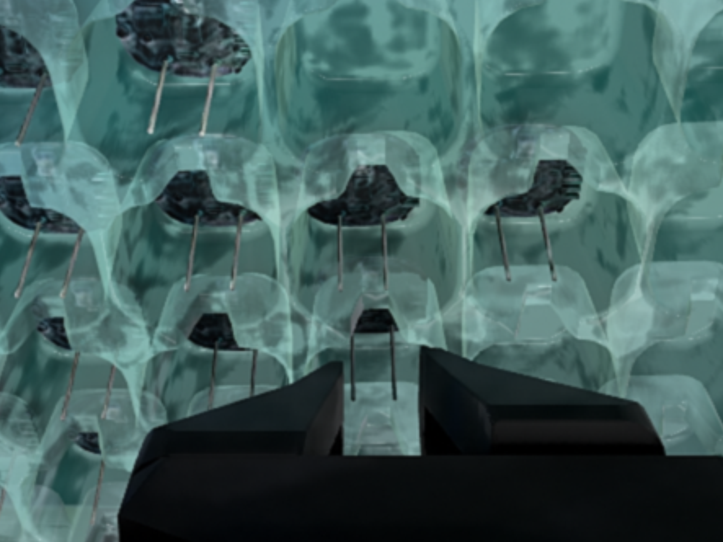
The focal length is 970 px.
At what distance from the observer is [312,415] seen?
4.87 inches

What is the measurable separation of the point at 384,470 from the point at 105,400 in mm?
107

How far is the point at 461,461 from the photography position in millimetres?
108

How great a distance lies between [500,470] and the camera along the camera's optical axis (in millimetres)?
107

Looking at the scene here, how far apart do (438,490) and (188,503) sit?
27 millimetres

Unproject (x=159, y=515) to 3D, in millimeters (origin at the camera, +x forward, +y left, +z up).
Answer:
(101, 21, -25)

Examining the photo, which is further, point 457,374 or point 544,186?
point 544,186

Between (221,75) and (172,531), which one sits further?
(221,75)

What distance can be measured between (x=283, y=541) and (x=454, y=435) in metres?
0.044

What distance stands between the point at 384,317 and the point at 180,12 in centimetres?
7.6

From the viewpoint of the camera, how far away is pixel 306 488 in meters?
0.105

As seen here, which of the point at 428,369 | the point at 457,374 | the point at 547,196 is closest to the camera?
the point at 457,374

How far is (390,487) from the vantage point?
105 mm

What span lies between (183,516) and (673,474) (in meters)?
0.053

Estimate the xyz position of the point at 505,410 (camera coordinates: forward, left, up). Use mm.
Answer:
(111, -16, -16)

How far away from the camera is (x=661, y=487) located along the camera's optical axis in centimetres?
10.4

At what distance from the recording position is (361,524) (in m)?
0.101

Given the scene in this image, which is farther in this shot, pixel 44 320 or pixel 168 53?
pixel 44 320

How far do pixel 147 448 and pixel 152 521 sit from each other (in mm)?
13

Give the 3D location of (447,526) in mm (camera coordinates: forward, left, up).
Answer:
(101, -9, -27)

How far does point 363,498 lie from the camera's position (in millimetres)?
104

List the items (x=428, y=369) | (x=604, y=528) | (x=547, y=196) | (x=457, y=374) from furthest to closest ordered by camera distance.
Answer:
(x=547, y=196) > (x=428, y=369) > (x=457, y=374) > (x=604, y=528)

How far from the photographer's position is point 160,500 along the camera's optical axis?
0.103 metres
